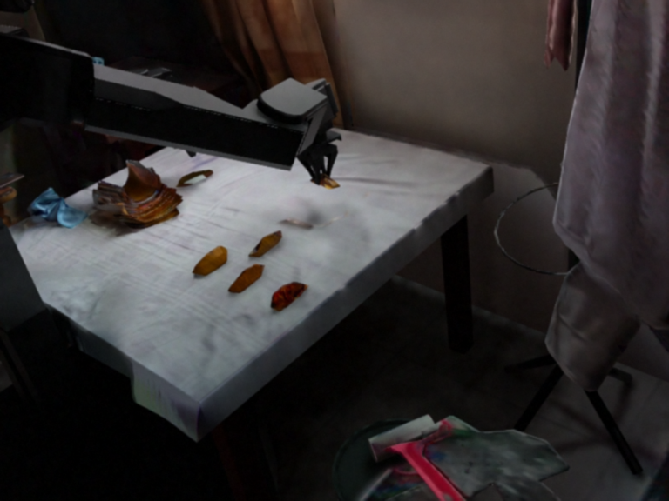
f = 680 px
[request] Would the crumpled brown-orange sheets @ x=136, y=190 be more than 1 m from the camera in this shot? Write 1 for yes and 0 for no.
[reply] 1
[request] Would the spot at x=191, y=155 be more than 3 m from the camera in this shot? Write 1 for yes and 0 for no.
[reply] 0
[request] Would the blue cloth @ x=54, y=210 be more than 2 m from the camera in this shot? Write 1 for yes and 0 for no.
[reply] 0
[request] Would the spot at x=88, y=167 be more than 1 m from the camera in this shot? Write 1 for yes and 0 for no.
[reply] 1
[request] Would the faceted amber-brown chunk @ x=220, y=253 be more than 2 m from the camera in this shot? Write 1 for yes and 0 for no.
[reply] 0
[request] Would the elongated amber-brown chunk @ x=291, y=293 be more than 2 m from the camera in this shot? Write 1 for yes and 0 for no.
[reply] 0
